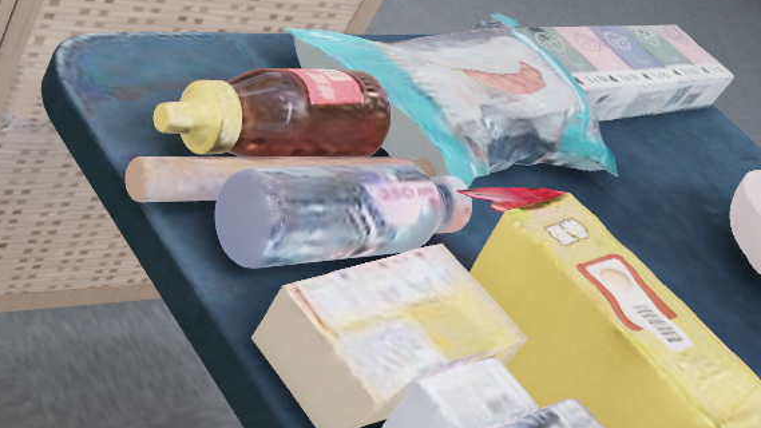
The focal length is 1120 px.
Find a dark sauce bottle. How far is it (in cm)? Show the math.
Location: (289, 119)
Opposite edges: (308, 69), (308, 156)
Size in the image = 156 − 69 = 87 px
Physical size ≈ 5.2 cm
Depth = focal length × physical size ÷ size in the image = 1120 × 5.2 ÷ 87 = 66.9 cm
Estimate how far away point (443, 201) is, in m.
0.663
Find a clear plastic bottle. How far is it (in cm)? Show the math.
Location: (397, 207)
Opposite edges: (330, 166), (338, 259)
Size in the image = √((338 − 330)² + (259 − 166)²) = 93 px
Physical size ≈ 5.1 cm
Depth = focal length × physical size ÷ size in the image = 1120 × 5.1 ÷ 93 = 61.4 cm
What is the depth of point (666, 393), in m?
0.551
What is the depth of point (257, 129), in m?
0.643
